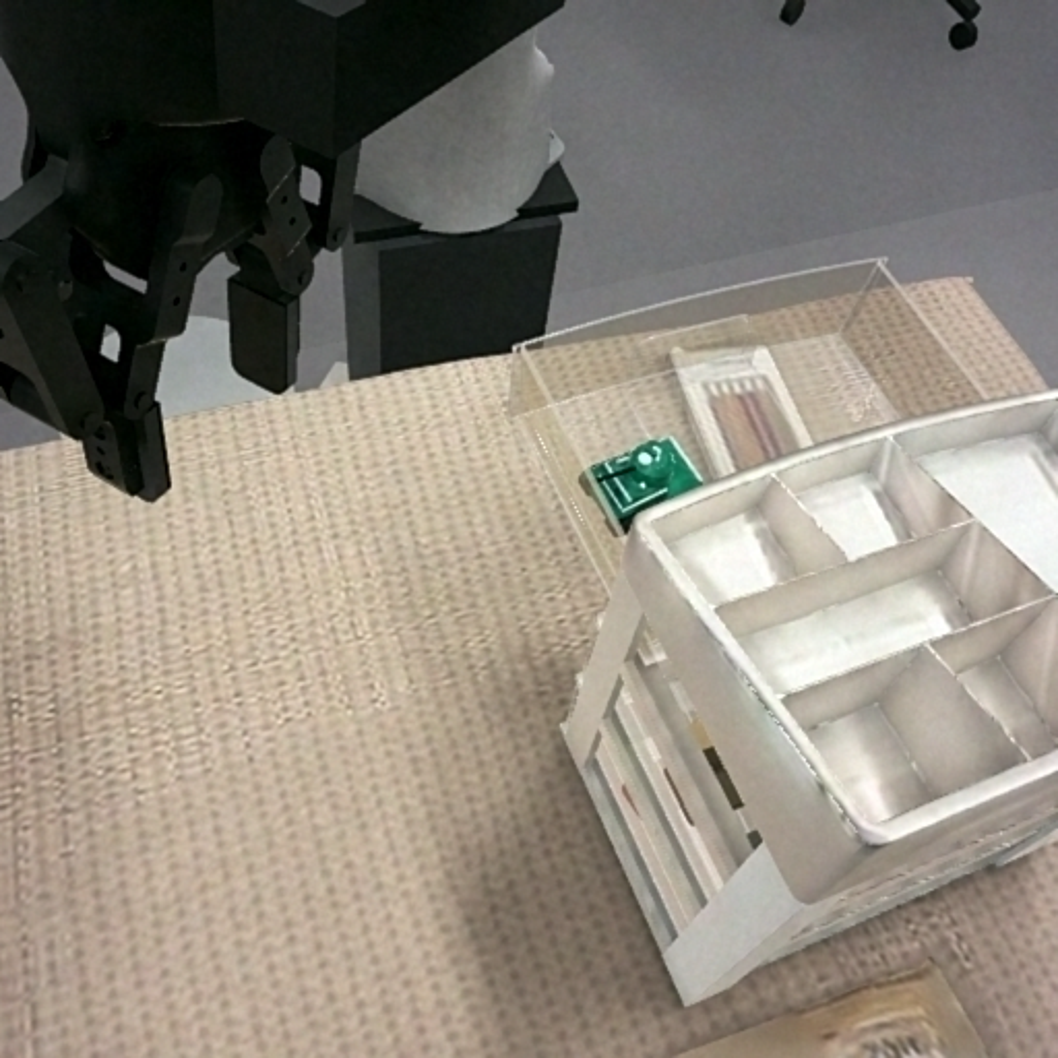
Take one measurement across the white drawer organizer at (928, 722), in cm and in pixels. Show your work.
Real size ≈ 30.6 cm
Edge pixels: (760, 279), (871, 917)
Size in the image = √((871 - 760)² + (917 - 279)²) = 648 px
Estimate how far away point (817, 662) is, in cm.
40.9
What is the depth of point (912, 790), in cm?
38.4
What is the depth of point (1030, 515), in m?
0.46
